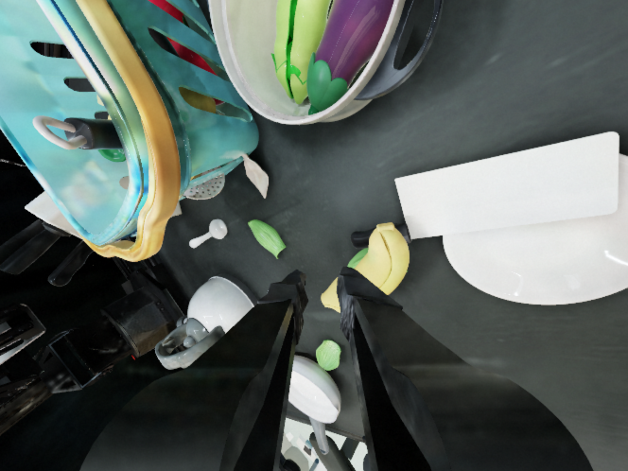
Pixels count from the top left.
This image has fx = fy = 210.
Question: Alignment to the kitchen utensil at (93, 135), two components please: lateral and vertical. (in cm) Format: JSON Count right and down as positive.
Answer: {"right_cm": -9.6, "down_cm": -6.1}

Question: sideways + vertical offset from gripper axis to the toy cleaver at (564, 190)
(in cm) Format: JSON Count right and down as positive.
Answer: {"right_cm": 13.1, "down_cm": -3.5}

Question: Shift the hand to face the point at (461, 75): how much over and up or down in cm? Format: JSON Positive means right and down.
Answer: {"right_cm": 8.5, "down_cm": -9.4}

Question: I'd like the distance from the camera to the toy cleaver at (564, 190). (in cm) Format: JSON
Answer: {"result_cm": 11.6}

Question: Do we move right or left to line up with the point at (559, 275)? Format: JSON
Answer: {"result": "right"}

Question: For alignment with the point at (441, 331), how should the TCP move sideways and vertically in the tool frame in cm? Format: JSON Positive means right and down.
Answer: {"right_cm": 11.5, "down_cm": 10.7}

